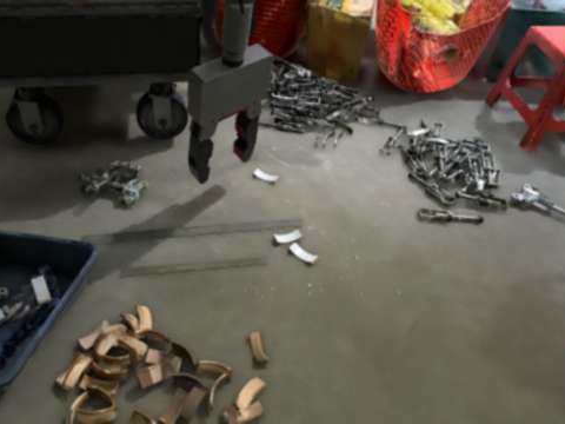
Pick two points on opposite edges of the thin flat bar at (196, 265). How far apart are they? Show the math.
Actual size ≈ 30.7 cm
Opposite edges: (121, 272), (267, 259)
Size in the image = sqrt((267 - 121)^2 + (272 - 259)^2) = 147 px
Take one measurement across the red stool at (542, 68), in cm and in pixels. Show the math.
Actual size ≈ 31.4 cm
Opposite edges: (542, 25), (542, 137)
Size in the image = 137 - 25 = 112 px
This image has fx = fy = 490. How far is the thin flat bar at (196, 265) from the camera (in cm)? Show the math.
Distance = focal length * actual size / size in the image = 490 * 30.7 / 147 = 102.3 cm
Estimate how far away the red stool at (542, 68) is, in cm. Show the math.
Distance = focal length * actual size / size in the image = 490 * 31.4 / 112 = 137.4 cm
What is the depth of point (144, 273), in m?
1.004
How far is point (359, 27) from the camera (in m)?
1.519
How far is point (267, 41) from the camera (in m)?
1.640
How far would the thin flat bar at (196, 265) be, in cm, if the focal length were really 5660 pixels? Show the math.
Distance = focal length * actual size / size in the image = 5660 * 30.7 / 147 = 1182.1 cm
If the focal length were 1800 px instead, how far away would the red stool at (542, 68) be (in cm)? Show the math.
Distance = focal length * actual size / size in the image = 1800 * 31.4 / 112 = 504.6 cm
